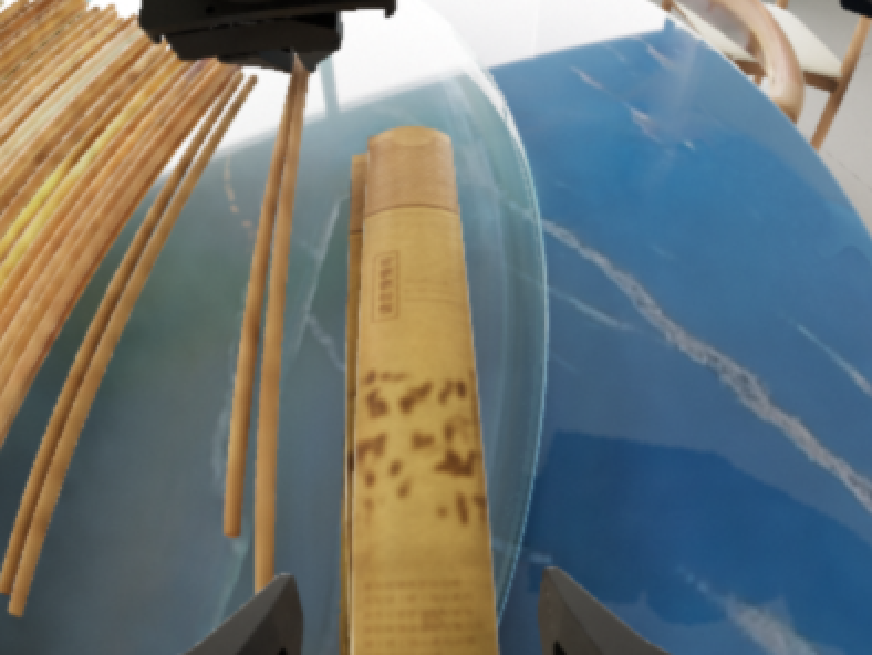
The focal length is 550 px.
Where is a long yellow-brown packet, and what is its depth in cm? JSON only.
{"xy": [401, 611], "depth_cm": 10.9}
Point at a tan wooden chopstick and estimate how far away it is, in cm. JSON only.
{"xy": [240, 401], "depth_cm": 15.4}
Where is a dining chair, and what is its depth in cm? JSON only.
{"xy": [735, 1], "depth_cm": 55.1}
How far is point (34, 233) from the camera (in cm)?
18.3
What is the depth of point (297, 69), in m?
0.272
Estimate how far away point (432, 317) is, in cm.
15.7
